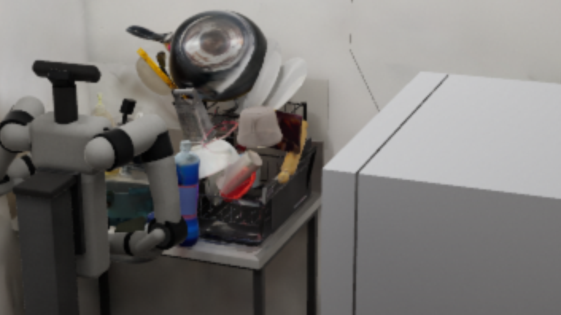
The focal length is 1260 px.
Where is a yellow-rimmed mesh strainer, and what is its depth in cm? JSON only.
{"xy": [147, 77], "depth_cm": 365.9}
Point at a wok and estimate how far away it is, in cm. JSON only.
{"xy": [202, 48], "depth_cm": 358.3}
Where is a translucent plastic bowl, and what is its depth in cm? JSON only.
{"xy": [259, 132], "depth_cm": 348.5}
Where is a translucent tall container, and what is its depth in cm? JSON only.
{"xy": [237, 174], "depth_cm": 352.2}
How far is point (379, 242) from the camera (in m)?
2.006
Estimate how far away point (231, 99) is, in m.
3.579
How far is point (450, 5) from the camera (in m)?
3.538
